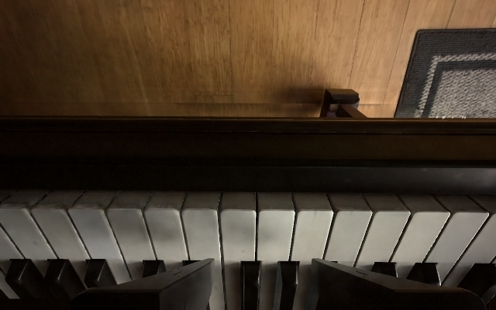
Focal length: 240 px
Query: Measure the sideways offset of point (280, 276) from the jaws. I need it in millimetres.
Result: right: 14
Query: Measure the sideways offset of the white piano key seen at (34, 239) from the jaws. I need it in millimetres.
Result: left: 153
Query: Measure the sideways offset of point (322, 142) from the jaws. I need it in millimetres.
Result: right: 45
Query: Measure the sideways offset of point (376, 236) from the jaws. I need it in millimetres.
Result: right: 74
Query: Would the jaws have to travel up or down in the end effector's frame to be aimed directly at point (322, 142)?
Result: up
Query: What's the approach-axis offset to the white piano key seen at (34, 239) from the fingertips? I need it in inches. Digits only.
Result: 0.6
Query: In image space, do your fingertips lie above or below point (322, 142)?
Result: below
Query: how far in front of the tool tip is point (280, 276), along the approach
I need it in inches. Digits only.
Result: 1.0
